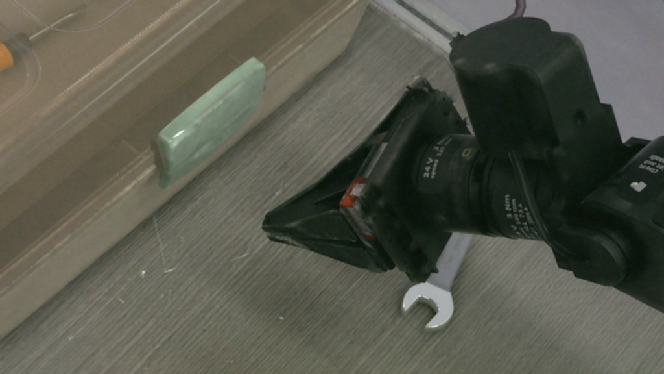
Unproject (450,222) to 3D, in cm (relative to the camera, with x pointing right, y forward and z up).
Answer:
(6.8, 113.1, -2.0)

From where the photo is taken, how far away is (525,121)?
3.471 feet

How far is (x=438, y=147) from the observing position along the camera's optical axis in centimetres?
113.6

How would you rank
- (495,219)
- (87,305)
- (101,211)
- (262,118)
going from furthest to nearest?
(262,118)
(87,305)
(101,211)
(495,219)

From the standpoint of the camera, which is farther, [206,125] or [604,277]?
[206,125]

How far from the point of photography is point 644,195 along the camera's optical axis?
3.362ft

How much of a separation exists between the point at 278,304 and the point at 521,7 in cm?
27.6

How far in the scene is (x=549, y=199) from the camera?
1.08 m

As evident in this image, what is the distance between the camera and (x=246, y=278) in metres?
1.34

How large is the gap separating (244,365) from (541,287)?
0.715 ft

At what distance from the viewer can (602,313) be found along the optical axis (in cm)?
136.5

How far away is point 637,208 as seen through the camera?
1.02 meters

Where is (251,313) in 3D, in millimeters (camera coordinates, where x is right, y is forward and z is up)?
(-54, 1324, -84)

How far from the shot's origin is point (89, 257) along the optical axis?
130.5 cm

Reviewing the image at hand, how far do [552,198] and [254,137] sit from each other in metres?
0.38

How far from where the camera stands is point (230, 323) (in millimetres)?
1317

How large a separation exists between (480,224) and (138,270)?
301mm

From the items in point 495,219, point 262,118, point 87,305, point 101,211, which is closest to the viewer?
point 495,219

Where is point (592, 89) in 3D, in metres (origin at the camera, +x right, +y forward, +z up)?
(0.138, 1.057, 0.052)

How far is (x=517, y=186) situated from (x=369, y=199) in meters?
0.09

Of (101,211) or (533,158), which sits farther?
(101,211)

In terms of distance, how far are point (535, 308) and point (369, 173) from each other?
0.866ft
